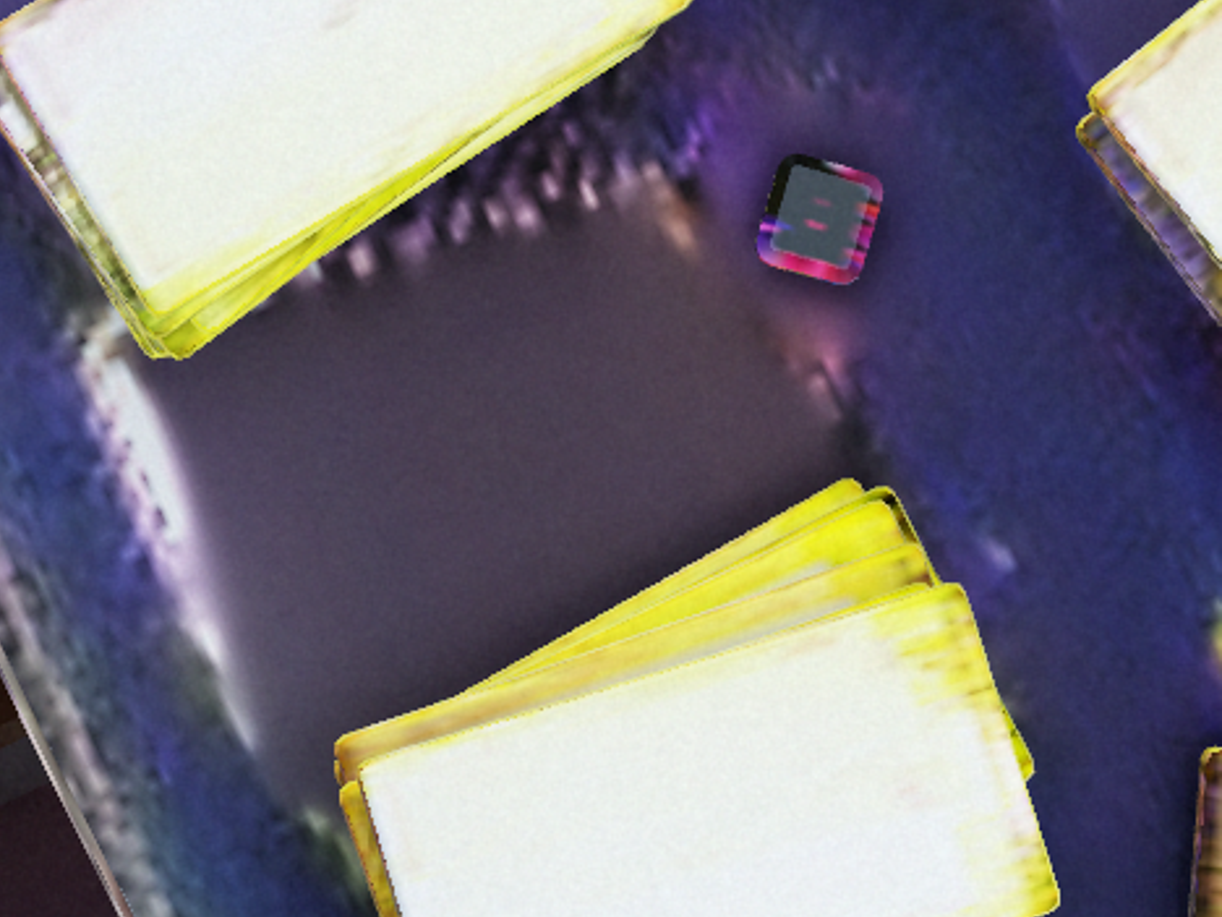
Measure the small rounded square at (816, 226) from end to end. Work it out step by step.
Actual size ≈ 2.1 cm
Edge pixels: (803, 274), (834, 164)
Apparent size = √((834 - 803)² + (274 - 164)²) = 114 px
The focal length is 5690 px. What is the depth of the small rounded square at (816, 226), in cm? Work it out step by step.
Depth = focal length × actual size / apparent size = 5690 × 2.1 / 114 = 104.8 cm
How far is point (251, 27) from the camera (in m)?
1.005
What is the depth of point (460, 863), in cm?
99.3
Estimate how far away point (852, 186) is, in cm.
106.4
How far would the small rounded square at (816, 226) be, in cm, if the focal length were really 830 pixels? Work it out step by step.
Depth = focal length × actual size / apparent size = 830 × 2.1 / 114 = 15.3 cm
